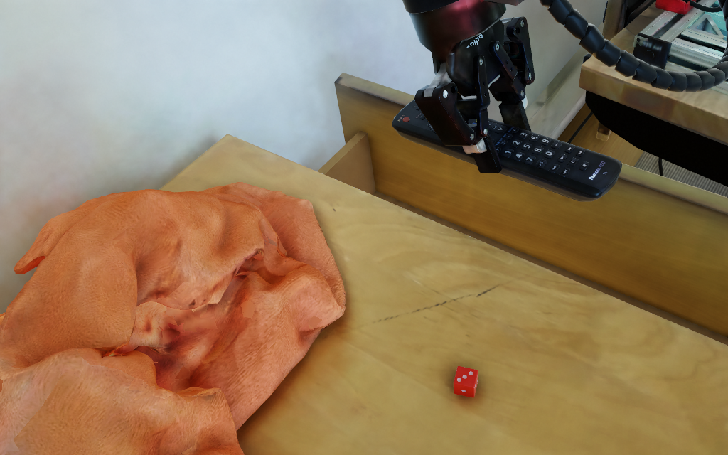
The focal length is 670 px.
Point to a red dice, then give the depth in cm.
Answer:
[463, 376], 47.2 cm

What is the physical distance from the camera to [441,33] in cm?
52.3

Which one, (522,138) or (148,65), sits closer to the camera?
(522,138)

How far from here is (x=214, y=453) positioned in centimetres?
40.9

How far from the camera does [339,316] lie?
0.520 metres

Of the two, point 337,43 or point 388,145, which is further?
point 337,43

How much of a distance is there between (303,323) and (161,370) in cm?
10.8

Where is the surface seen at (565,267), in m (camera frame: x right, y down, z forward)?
(0.244, 0.049, 0.814)

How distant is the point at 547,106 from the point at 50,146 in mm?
1294

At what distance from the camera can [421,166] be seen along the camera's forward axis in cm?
85.2

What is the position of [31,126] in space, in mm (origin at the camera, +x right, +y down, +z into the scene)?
(-299, -91, 604)

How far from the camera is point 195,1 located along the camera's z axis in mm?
700

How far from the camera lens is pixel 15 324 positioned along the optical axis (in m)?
0.401

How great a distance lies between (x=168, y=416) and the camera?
0.387 metres

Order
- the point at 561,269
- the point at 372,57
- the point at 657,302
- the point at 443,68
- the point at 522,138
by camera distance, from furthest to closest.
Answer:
1. the point at 372,57
2. the point at 561,269
3. the point at 657,302
4. the point at 522,138
5. the point at 443,68

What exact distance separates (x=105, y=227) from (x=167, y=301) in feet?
0.214

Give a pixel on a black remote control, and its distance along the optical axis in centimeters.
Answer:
(571, 170), 56.1 centimeters

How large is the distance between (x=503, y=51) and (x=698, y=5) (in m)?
0.319

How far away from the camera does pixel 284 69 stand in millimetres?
853
